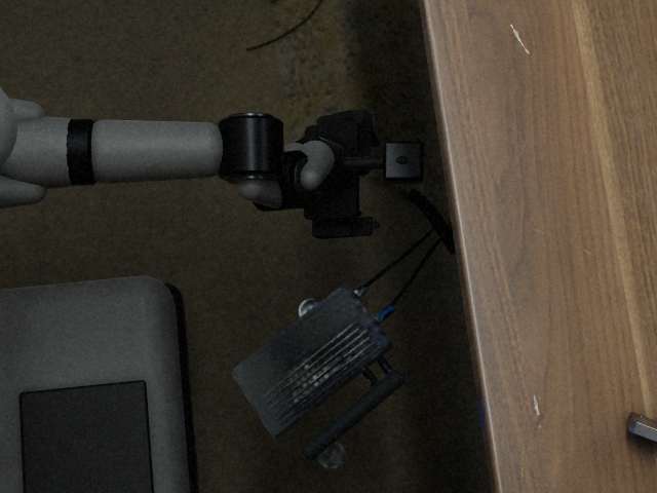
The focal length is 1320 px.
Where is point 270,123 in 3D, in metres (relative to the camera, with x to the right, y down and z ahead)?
(-0.055, -0.116, 1.248)

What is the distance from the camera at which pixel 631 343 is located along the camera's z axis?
901 millimetres

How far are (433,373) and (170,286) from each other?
1.227ft

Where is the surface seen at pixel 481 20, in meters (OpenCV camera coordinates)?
(0.112, -0.166, 0.964)

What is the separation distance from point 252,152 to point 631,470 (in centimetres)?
51.2

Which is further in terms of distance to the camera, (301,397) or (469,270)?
(301,397)

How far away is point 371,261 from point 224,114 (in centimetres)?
29.8

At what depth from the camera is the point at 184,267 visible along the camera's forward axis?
1.80 meters

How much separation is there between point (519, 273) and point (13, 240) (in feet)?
3.48

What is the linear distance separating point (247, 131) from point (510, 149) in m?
0.37

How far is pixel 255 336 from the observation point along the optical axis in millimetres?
1782

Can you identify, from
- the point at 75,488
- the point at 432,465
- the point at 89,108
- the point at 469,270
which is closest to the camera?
the point at 469,270

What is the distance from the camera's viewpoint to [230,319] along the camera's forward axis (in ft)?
5.86

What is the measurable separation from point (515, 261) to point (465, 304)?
0.05 m

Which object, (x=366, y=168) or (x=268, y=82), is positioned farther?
(x=268, y=82)

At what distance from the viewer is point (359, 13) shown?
1916mm

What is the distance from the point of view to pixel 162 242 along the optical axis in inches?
71.43

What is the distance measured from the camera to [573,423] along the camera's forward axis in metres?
0.89

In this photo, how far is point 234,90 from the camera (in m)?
1.88

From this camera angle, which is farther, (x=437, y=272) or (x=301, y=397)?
(x=437, y=272)

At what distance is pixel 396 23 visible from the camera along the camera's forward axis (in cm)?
191.4

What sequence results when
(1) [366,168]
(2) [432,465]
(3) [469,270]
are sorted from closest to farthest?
1. (3) [469,270]
2. (1) [366,168]
3. (2) [432,465]

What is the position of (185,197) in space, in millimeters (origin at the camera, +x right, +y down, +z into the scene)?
(-200, -68, 1833)
